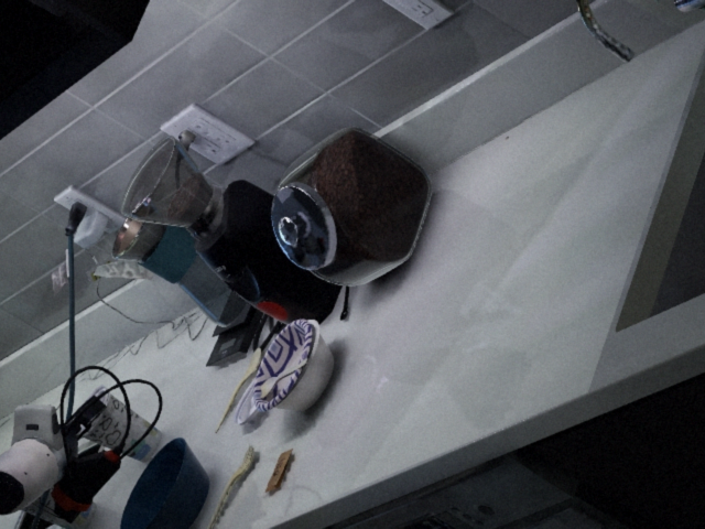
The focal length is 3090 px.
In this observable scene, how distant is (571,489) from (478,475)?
124 millimetres

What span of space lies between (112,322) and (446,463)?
1.474 meters

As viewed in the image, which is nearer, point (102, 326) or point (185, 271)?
point (185, 271)

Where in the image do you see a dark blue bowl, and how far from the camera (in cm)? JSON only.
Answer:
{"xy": [174, 472], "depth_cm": 477.3}

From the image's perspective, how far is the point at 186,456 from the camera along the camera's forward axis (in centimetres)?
465.7

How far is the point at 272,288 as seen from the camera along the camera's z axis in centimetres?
461.7

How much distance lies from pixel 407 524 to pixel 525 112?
61.6 centimetres

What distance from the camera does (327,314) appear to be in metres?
4.642

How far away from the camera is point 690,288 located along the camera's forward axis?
3.836 m

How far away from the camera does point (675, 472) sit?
383.0 cm

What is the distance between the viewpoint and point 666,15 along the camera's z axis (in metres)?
4.041

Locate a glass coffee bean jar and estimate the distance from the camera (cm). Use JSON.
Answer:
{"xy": [375, 201], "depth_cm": 445.6}

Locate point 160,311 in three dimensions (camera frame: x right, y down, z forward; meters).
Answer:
(-0.329, 0.080, 5.282)

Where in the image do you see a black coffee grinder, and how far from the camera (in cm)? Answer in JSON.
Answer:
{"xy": [220, 216], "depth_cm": 460.3}

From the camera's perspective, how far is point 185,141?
472.9cm

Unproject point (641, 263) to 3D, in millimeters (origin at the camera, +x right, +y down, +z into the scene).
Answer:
(357, -1, 3804)

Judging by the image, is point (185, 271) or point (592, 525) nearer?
point (592, 525)

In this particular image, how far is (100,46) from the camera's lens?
395.1 cm

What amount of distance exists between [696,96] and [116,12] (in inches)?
29.31
